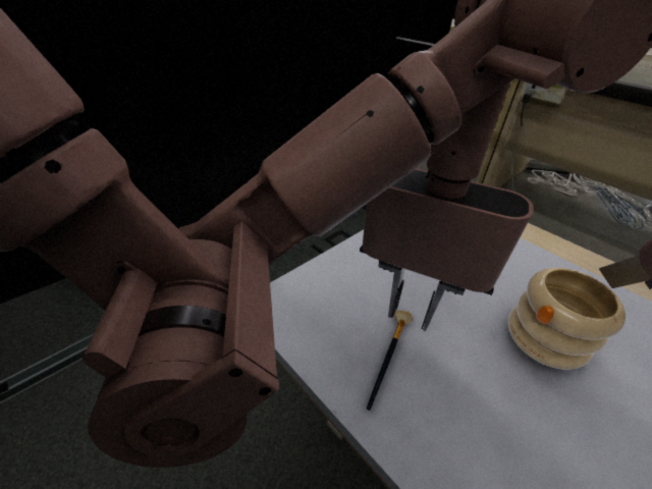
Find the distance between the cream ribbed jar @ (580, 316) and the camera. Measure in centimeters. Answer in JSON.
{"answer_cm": 38.6}

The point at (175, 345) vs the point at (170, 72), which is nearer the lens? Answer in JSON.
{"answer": "point at (175, 345)"}

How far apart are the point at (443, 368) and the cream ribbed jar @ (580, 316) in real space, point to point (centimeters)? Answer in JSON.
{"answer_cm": 16.6}

